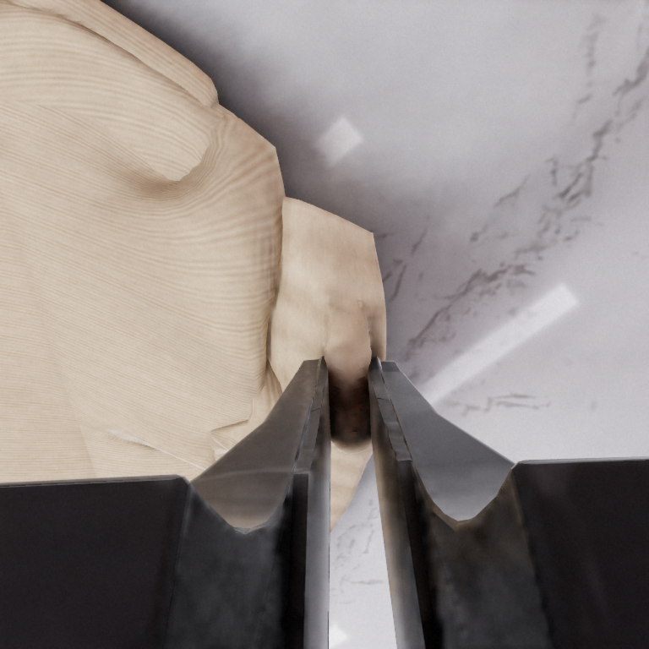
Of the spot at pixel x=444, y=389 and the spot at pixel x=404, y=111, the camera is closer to the spot at pixel x=404, y=111.
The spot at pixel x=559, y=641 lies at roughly 3.0 centimeters from the camera.
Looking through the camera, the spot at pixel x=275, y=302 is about 16.0 centimeters away.
